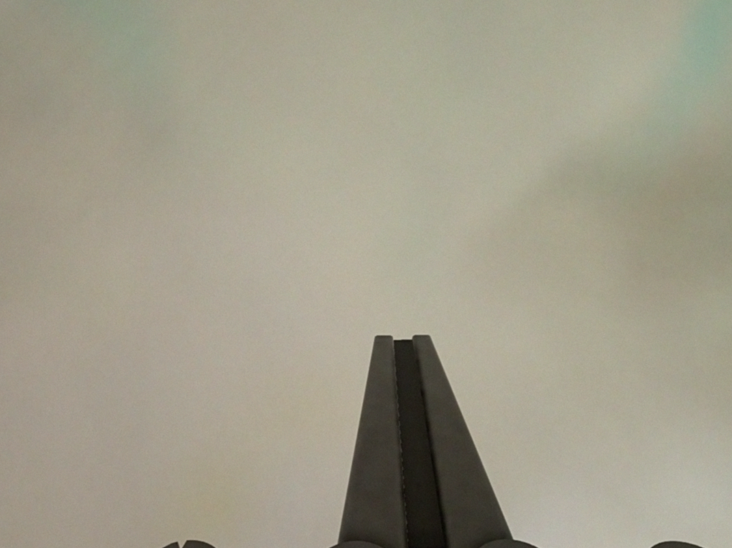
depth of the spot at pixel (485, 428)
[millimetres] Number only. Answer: 409
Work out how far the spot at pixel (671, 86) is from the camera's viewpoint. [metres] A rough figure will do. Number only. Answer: 0.39
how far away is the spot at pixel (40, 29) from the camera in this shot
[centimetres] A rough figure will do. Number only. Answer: 80
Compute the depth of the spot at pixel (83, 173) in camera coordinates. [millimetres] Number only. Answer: 694
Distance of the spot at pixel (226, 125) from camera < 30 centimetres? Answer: no
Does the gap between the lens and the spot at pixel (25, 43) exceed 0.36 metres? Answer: yes
